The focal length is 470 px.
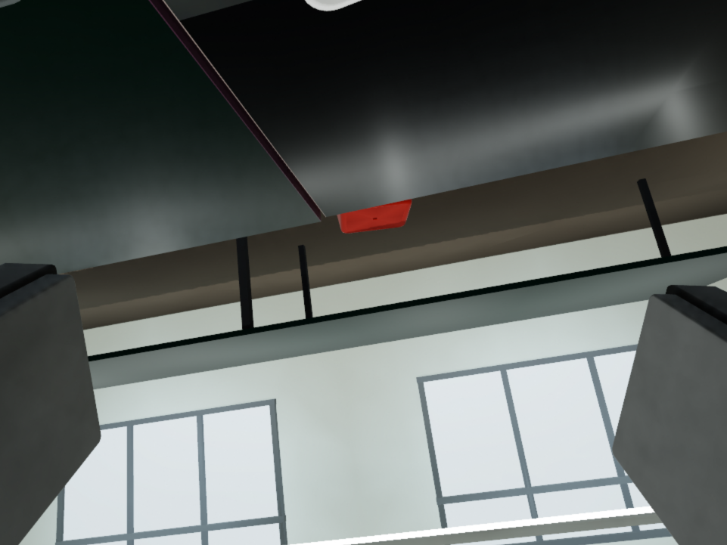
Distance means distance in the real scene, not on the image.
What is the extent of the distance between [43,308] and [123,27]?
458 millimetres

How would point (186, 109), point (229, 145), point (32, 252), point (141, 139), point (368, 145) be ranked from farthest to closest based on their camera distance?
point (32, 252), point (368, 145), point (229, 145), point (141, 139), point (186, 109)

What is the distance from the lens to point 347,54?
0.498 meters

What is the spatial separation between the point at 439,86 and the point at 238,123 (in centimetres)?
25.2

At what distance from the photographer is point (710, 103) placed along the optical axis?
714mm

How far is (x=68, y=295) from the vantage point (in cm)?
6.2

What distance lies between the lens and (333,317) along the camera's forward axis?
2032 millimetres

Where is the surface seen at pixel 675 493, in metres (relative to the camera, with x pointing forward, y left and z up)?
(0.057, -0.038, -0.027)

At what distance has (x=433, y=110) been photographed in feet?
2.047

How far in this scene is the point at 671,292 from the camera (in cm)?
6.3

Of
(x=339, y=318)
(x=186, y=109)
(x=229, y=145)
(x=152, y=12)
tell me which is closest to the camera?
(x=152, y=12)

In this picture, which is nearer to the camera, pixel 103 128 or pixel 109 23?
pixel 109 23

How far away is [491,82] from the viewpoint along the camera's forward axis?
0.583m

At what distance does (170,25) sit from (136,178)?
0.996 feet

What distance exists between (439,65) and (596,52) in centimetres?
19.6

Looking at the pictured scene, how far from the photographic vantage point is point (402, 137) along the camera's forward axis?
677 mm

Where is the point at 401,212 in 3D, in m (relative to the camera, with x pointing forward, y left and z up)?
(1.789, -0.145, 0.229)

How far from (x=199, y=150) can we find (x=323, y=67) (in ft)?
0.708

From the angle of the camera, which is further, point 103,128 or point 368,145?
point 368,145

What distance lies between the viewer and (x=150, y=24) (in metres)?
0.417

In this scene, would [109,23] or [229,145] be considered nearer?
[109,23]

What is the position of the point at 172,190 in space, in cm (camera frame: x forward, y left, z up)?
(71.7, 29.3, 12.6)

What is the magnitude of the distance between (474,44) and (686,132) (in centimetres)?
52.2
